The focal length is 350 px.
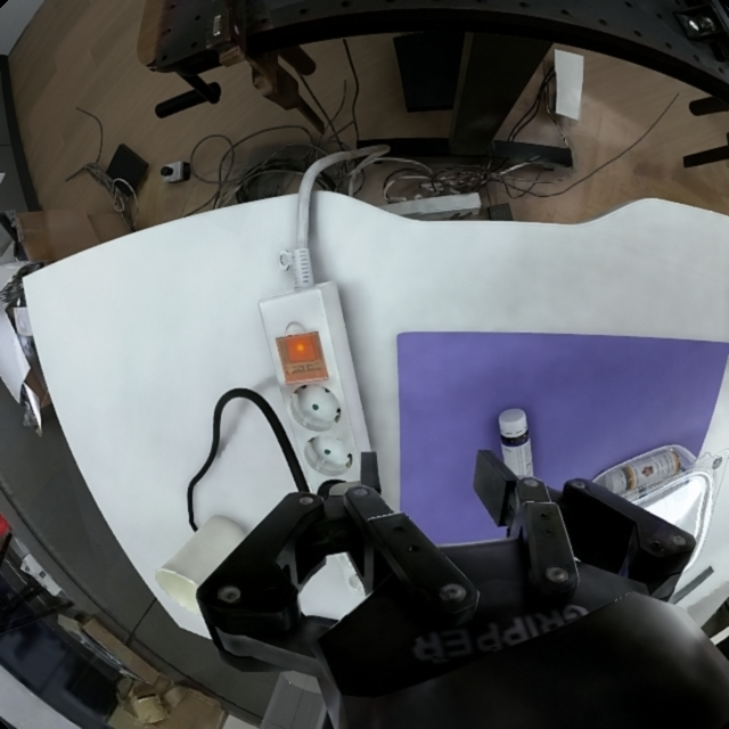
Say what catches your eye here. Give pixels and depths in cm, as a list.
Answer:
- white power strip [304,311]: 22.7 cm

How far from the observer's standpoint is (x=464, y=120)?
1.622ft

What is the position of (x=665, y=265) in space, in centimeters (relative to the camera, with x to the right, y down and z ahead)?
(24.2, -7.9, 20.1)

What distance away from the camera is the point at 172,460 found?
0.362 meters

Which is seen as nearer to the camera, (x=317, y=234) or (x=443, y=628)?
(x=443, y=628)

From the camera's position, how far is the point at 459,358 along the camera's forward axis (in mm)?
259

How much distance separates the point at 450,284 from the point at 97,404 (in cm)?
43.9

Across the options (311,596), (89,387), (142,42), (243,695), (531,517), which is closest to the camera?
(531,517)

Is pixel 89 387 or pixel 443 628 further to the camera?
pixel 89 387

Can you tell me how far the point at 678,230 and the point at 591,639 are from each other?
0.310 meters

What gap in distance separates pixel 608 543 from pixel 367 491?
89mm

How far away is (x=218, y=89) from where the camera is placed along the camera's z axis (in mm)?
307

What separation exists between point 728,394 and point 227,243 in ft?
1.638

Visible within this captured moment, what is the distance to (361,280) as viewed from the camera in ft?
0.834

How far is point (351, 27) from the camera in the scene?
172mm

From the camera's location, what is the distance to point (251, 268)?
26.6cm

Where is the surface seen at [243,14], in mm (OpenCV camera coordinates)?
(-85, -245, 147)

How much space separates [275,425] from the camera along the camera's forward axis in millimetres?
209
